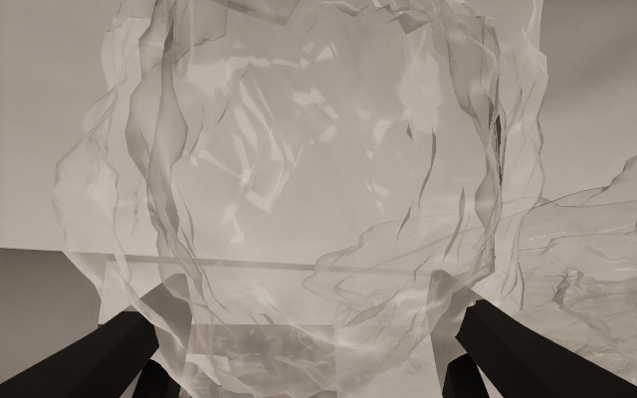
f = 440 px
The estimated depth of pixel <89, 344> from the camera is eight centimetres.
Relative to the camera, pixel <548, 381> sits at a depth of six centimetres.
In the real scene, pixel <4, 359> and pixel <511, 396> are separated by twenty-eight centimetres, point to point.
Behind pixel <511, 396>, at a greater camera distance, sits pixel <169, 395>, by three centimetres.
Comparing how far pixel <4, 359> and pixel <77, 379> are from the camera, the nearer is pixel <77, 379>.
